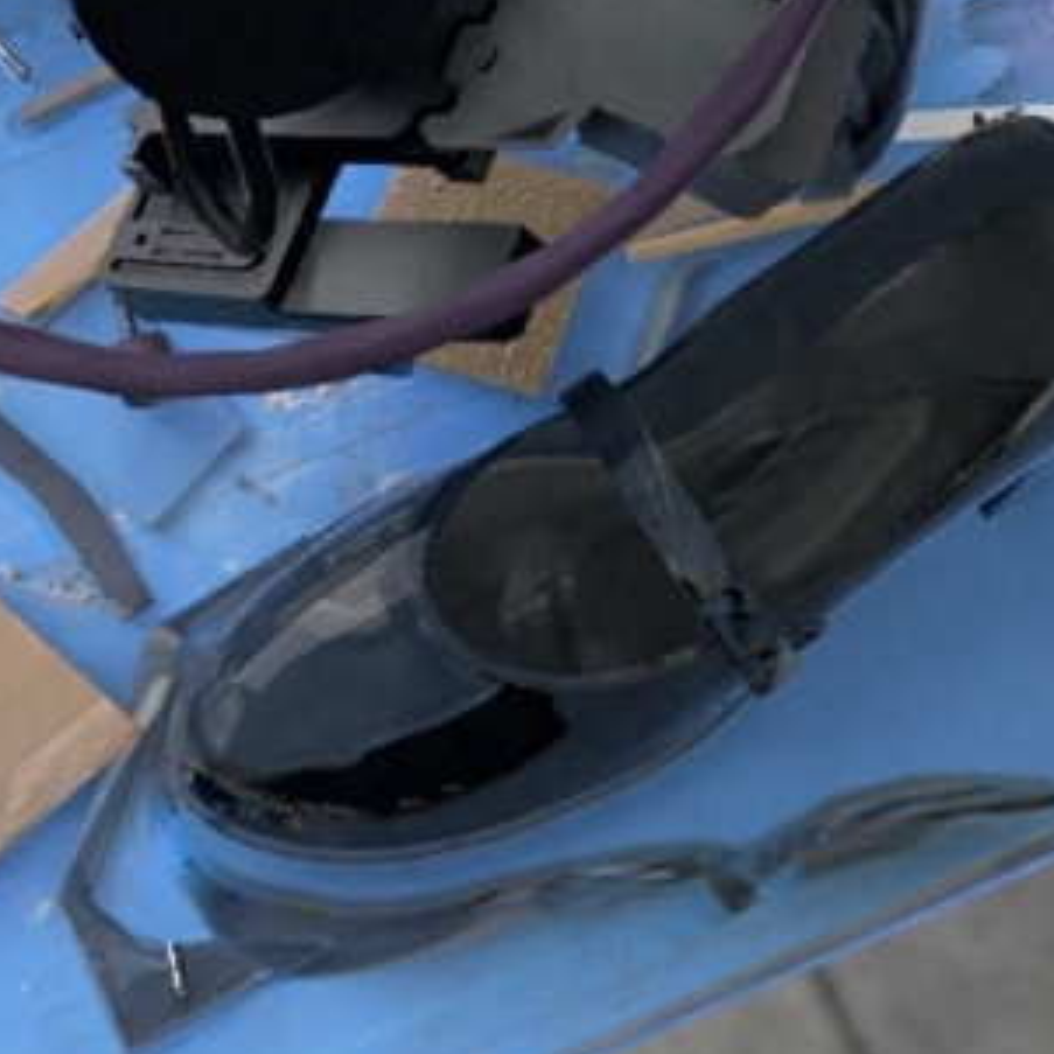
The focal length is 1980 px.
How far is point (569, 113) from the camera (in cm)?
33.6
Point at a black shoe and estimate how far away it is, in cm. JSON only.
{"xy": [463, 593], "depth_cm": 46.5}
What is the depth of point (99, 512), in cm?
47.9
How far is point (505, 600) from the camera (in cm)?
46.5
